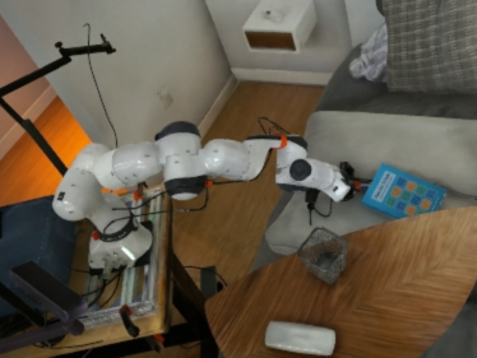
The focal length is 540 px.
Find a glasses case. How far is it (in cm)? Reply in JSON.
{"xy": [282, 340], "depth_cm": 124.2}
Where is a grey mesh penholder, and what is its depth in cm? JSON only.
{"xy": [323, 265], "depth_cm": 137.4}
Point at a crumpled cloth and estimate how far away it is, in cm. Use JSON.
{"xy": [364, 61], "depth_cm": 256.0}
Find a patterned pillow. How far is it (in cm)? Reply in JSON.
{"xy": [420, 43], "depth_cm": 222.0}
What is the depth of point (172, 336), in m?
2.296
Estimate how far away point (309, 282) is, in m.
1.355
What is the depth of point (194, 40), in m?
3.146
